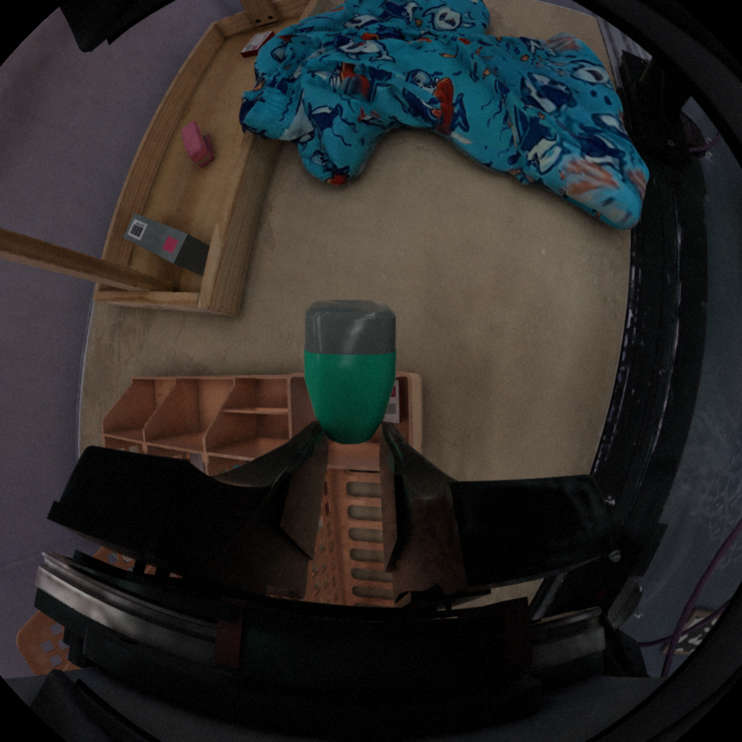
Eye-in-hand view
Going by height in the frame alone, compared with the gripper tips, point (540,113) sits higher.
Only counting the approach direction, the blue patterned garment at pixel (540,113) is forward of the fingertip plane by 26.1 centimeters.
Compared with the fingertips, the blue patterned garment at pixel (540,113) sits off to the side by 17.2 centimeters to the right.
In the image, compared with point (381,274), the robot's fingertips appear lower.
